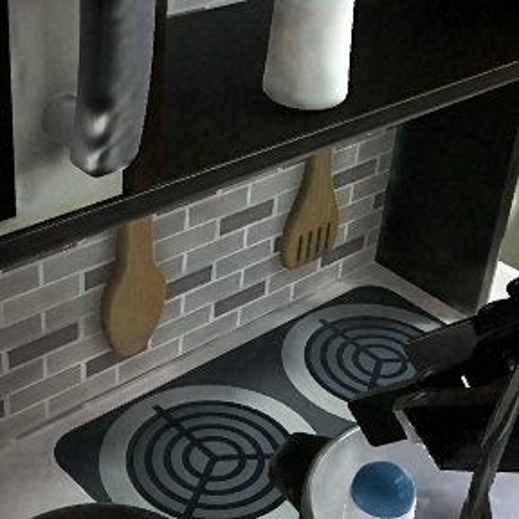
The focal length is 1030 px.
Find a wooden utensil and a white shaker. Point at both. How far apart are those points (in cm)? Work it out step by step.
Wooden utensil: pixel (132, 291), depth ~ 53.1 cm
White shaker: pixel (292, 54), depth ~ 39.2 cm
Offset in the image plane ~ 12.4 cm
Depth offset = 53.1 - 39.2 = 13.9 cm
Total distance = sqrt(offset in the image plane**2 + depth offset**2) = sqrt(12.4**2 + 13.9**2) = 18.6 cm
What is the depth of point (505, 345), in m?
0.360
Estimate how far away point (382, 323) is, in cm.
64.5
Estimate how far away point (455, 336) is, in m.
0.428
